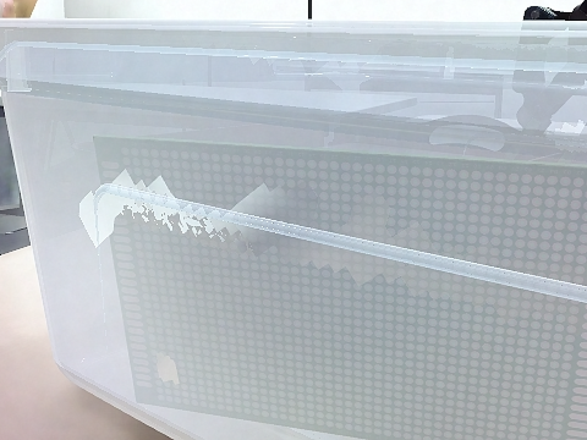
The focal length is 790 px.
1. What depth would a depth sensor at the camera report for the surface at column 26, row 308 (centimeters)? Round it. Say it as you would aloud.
thirty-one centimetres
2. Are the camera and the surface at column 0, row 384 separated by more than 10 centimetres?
yes
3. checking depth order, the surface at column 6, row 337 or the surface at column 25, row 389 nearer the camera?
the surface at column 25, row 389
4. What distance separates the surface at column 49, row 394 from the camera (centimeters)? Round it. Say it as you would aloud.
twenty-four centimetres
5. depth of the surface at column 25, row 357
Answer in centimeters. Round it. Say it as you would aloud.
twenty-seven centimetres
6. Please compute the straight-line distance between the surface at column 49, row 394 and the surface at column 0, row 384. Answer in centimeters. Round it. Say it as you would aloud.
two centimetres
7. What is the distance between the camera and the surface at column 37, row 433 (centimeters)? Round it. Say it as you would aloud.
twenty-two centimetres
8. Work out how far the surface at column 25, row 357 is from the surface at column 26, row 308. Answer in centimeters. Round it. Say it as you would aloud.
five centimetres
